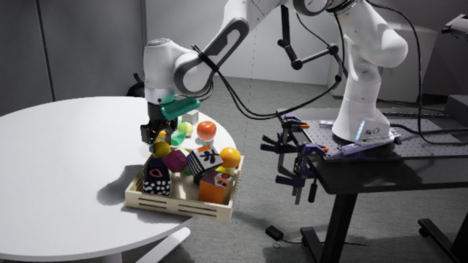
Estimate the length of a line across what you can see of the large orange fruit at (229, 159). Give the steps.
Actual size ≈ 7.0 cm
Endpoints: (229, 147), (229, 168)
Apparent size = 168 − 147 = 21 px
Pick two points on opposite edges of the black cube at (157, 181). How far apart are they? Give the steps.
Actual size ≈ 7.7 cm
Endpoints: (142, 181), (170, 181)
Apparent size = 170 − 142 = 28 px
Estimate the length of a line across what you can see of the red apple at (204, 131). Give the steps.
Actual size ≈ 7.3 cm
Endpoints: (196, 131), (216, 131)
Apparent size = 216 − 196 = 20 px
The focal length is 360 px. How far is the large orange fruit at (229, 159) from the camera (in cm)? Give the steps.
Distance = focal length × actual size ÷ apparent size = 360 × 7.0 ÷ 21 = 120.0 cm
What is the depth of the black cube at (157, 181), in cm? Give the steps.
Distance = focal length × actual size ÷ apparent size = 360 × 7.7 ÷ 28 = 99.0 cm
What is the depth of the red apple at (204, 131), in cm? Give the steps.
Distance = focal length × actual size ÷ apparent size = 360 × 7.3 ÷ 20 = 131.4 cm
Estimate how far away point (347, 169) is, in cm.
119.5
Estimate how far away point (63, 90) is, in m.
2.245
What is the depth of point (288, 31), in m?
1.547
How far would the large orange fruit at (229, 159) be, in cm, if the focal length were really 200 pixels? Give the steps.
Distance = focal length × actual size ÷ apparent size = 200 × 7.0 ÷ 21 = 66.7 cm
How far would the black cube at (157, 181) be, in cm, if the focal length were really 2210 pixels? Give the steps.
Distance = focal length × actual size ÷ apparent size = 2210 × 7.7 ÷ 28 = 607.8 cm
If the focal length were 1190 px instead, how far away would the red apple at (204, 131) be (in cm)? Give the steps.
Distance = focal length × actual size ÷ apparent size = 1190 × 7.3 ÷ 20 = 434.4 cm
